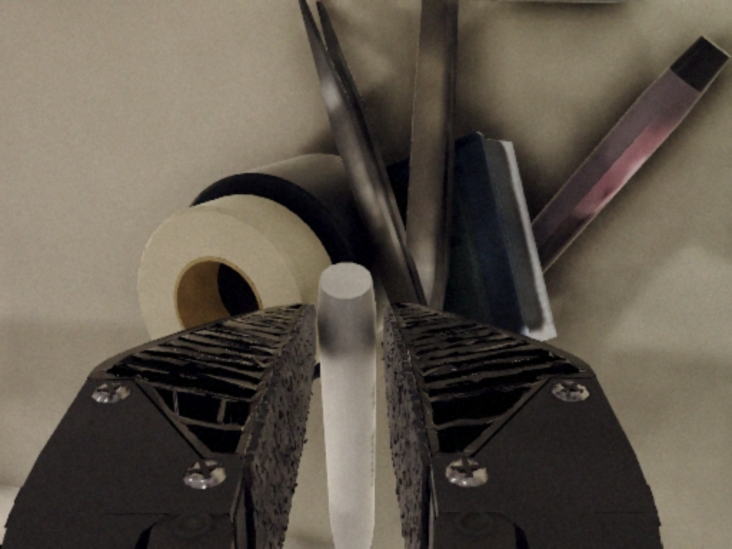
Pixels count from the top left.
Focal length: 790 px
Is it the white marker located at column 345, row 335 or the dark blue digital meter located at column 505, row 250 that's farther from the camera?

the dark blue digital meter

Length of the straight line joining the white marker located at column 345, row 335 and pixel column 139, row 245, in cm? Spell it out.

thirteen centimetres

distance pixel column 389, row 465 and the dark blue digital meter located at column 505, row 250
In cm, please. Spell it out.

nine centimetres

